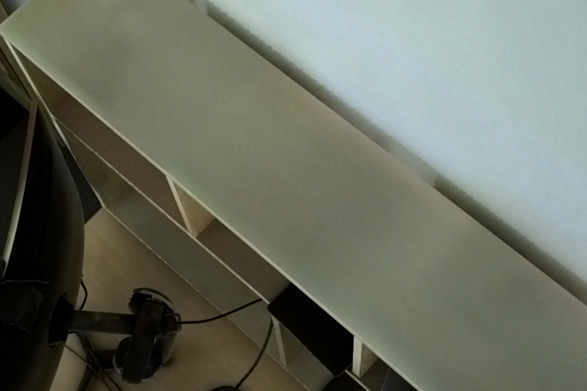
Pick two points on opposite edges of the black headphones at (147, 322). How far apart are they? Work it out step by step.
True span ≈ 20.0 cm
Endpoints: (130, 383), (157, 290)
Apparent span = √((157 − 130)² + (383 − 290)²) = 97 px
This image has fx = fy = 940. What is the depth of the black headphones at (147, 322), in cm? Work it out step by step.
Depth = focal length × true span / apparent span = 940 × 20.0 / 97 = 193.8 cm
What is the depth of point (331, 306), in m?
1.38
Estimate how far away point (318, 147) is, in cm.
146.6
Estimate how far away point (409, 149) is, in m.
1.45
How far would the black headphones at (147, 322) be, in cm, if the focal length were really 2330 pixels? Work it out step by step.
Depth = focal length × true span / apparent span = 2330 × 20.0 / 97 = 480.4 cm
